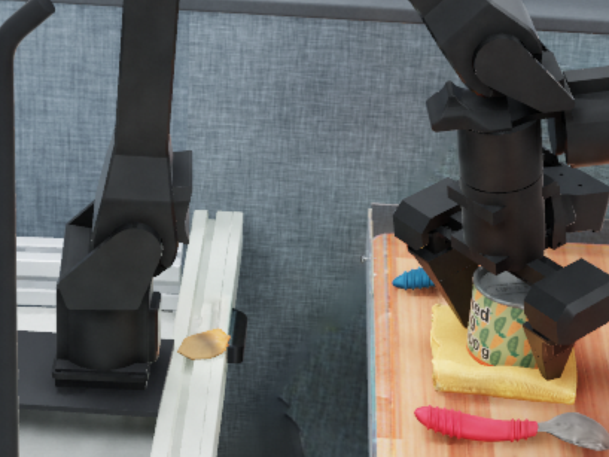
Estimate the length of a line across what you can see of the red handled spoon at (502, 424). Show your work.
Actual span ≈ 13.2 cm
Edge pixels: (415, 418), (608, 433)
Span in pixels = √((608 - 415)² + (433 - 418)²) = 194 px
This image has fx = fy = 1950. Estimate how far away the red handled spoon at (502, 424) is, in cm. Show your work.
Depth = focal length × actual span / span in pixels = 1950 × 13.2 / 194 = 132.7 cm
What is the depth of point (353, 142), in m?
1.58
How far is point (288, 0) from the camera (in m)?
1.53
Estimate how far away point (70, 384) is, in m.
1.32
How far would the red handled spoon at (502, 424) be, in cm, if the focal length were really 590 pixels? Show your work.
Depth = focal length × actual span / span in pixels = 590 × 13.2 / 194 = 40.1 cm
